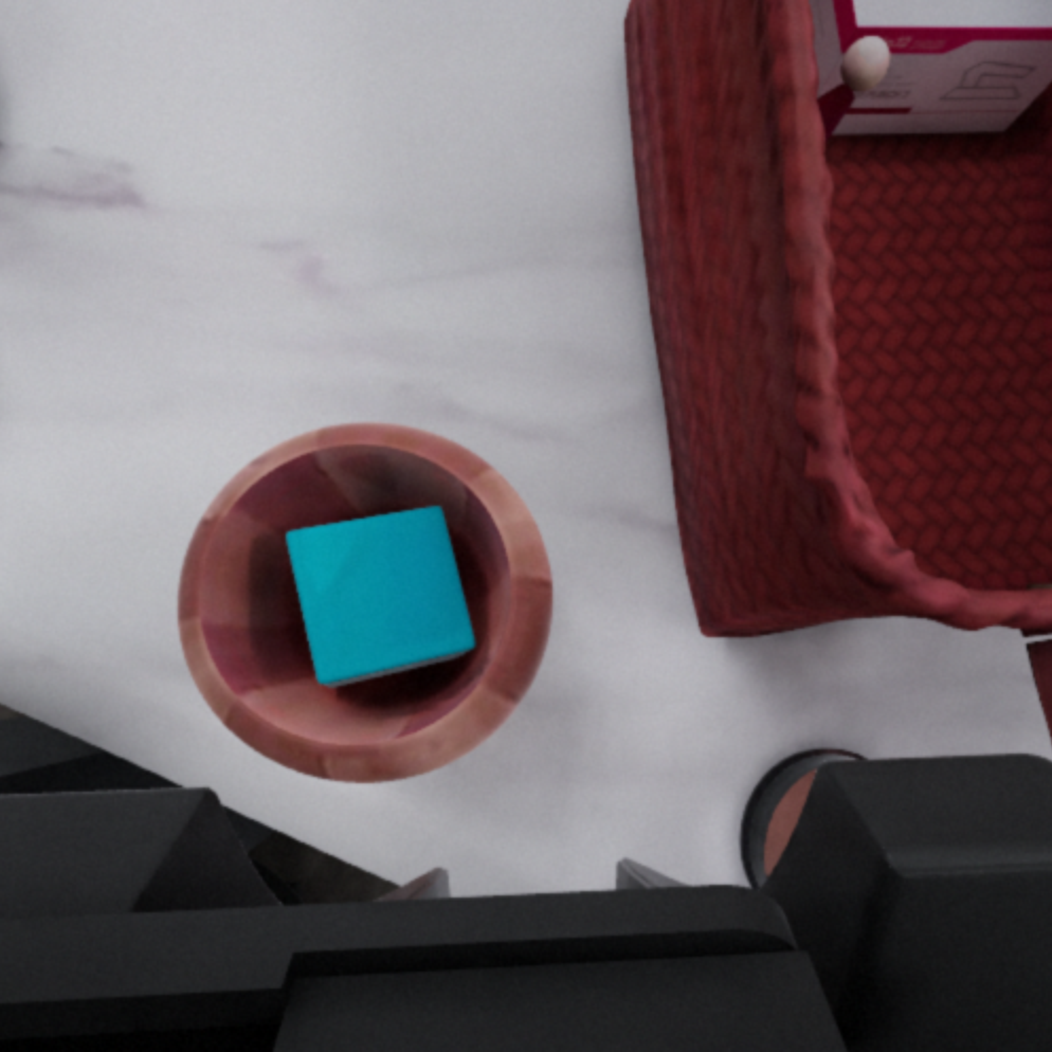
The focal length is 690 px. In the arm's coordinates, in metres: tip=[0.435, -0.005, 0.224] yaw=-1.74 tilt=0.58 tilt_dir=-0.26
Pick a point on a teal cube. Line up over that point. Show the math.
Teal cube: pixel (358, 583)
Going straight down, the gripper lands at: (512, 767)
Gap right in the image ≈ -0.040 m
Gap up in the image ≈ 0.069 m
Image right, in the arm's axes = (cos(yaw), sin(yaw)) = (cos(-1.74), sin(-1.74)) = (-0.168, -0.986)
Image up, in the arm's axes = (-sin(yaw), cos(yaw)) = (0.986, -0.168)
Move = gap right × image right + gap up × image up = -0.040 × (-0.168, -0.986) + 0.069 × (0.986, -0.168) = (0.075, 0.028) m
Goal = tip + move = (0.435, -0.005) + (0.075, 0.028) = (0.510, 0.023) m
Distance to move = √(0.075² + 0.028²) = 0.080 m
Already lined up (within 0.02 m)? 0.080 ≥ 0.02, so no
